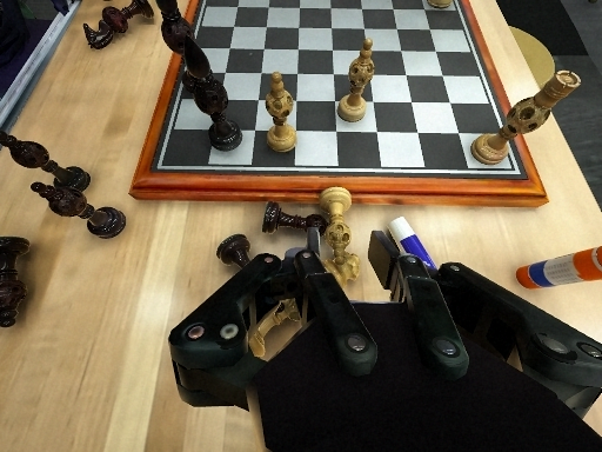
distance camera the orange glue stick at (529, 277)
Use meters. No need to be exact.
The camera is 0.19 m from the orange glue stick at (529, 277).
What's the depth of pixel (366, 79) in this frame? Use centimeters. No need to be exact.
About 20 cm.
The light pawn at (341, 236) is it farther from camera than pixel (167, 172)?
No
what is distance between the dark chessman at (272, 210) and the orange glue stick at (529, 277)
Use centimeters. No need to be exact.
~21 cm
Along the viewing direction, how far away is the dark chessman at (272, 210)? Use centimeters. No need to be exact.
20 cm from the camera.
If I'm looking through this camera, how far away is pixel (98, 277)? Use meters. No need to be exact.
Pixel (98, 277) sits about 0.21 m away.
